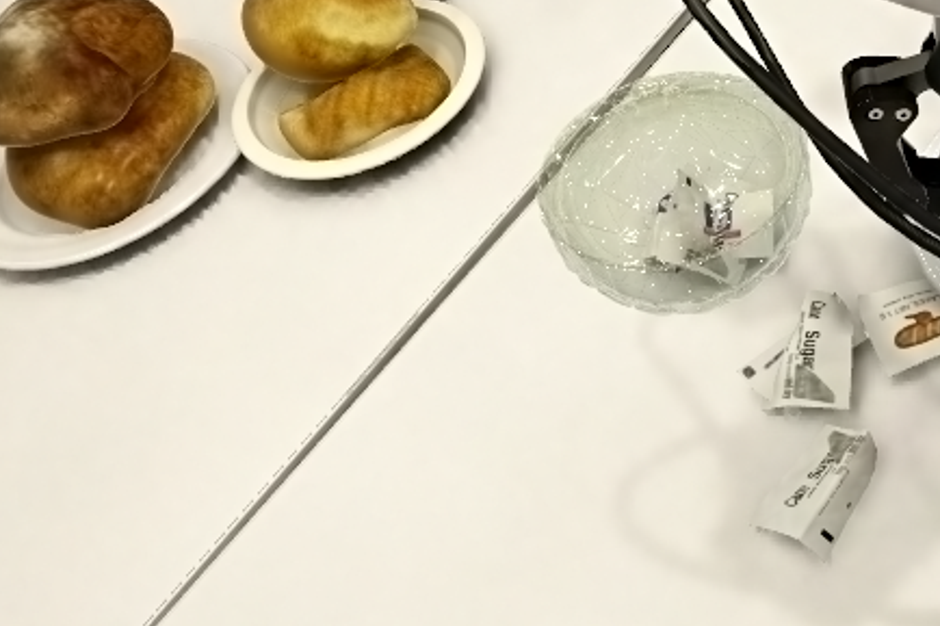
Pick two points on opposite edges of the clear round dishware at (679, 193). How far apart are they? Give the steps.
Real size ≈ 8.1 cm
Edges: (633, 82), (706, 257)
Size in the image = √((706 - 633)² + (257 - 82)²) = 190 px
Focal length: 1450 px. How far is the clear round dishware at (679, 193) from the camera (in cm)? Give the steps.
Distance = focal length × real size / size in the image = 1450 × 8.1 / 190 = 61.8 cm
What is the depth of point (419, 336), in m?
0.692
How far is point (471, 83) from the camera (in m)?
0.796
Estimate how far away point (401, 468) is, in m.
0.638
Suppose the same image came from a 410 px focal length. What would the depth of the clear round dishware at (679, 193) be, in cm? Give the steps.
Distance = focal length × real size / size in the image = 410 × 8.1 / 190 = 17.5 cm
